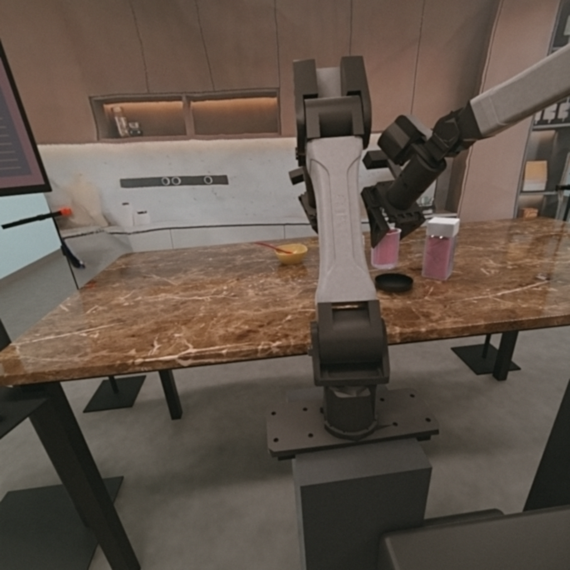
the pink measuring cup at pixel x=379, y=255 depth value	686 mm
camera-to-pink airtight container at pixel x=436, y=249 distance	740 mm
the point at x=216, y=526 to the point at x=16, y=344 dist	789 mm
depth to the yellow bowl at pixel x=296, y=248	980 mm
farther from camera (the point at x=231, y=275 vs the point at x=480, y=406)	the point at x=480, y=406
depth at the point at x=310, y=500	334 mm
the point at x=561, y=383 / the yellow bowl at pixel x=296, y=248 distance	1401 mm
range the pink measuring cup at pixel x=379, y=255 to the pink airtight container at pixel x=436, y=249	158 mm
